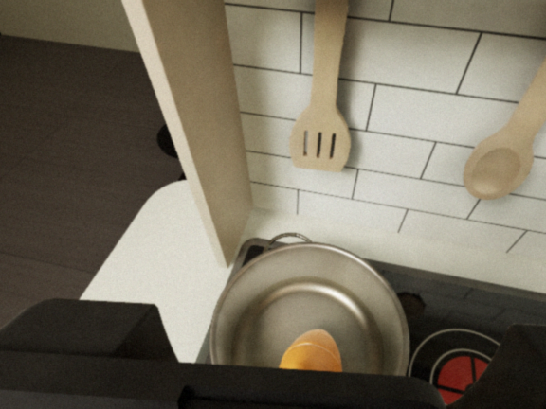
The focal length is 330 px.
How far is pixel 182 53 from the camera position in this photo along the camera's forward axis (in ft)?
0.544

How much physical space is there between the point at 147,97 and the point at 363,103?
4.731 feet

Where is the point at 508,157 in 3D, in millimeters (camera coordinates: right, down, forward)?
(145, -29, 192)

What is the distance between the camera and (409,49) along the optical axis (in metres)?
0.185

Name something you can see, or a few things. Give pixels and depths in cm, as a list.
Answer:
- orange carrot (309, 337): 20.3 cm
- wooden slotted spatula (322, 79): 19.2 cm

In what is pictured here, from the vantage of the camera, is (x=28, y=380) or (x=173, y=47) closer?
(x=28, y=380)

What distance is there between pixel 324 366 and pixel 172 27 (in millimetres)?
184

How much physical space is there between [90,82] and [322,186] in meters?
1.627

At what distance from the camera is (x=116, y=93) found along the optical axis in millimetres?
1508

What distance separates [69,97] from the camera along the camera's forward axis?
58.88 inches

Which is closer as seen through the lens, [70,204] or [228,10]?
[228,10]

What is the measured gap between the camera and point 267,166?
11.36 inches

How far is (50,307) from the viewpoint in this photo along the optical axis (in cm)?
5.2

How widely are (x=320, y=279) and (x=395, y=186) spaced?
9.8 cm

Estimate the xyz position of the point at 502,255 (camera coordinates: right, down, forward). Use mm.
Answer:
(210, 46, 285)

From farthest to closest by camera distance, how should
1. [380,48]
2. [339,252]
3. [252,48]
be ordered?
1. [339,252]
2. [252,48]
3. [380,48]

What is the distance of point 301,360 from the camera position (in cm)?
18.0

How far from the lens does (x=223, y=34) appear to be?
0.670ft
